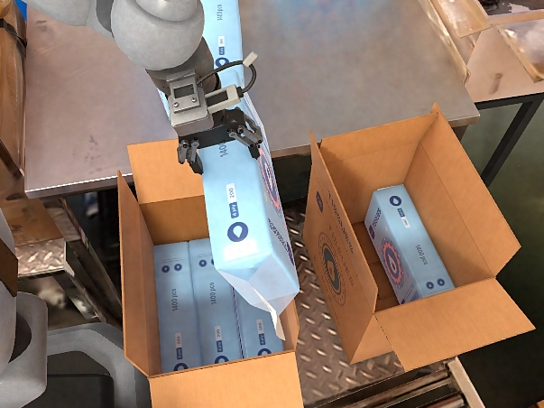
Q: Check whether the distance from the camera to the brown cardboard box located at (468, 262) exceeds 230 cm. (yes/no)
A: no
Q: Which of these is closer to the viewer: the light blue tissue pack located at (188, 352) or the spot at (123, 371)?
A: the light blue tissue pack located at (188, 352)
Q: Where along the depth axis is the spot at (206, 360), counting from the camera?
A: around 117 cm
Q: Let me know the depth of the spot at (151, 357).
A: around 104 cm
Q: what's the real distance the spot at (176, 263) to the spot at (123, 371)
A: around 42 cm
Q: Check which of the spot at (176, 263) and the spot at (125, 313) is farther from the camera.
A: the spot at (176, 263)
